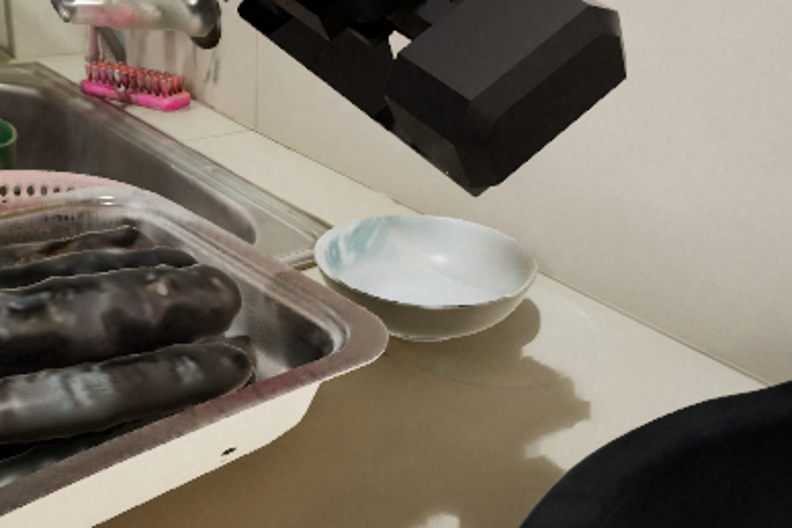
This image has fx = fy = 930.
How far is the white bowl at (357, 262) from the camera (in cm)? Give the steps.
True size ≈ 12.7 cm
Edges: (323, 278), (535, 278)
Size in pixels = 535 − 323 = 212 px
Distance = focal length × true size / size in pixels = 930 × 12.7 / 212 = 55.7 cm
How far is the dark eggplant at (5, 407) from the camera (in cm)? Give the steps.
True size ≈ 2.6 cm
Edges: (0, 378), (12, 441)
Size in pixels = √((12 − 0)² + (441 − 378)²) = 64 px
Distance = focal length × true size / size in pixels = 930 × 2.6 / 64 = 37.8 cm
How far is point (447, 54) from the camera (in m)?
0.258
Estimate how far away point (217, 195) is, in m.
0.759
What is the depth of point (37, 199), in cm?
55.7
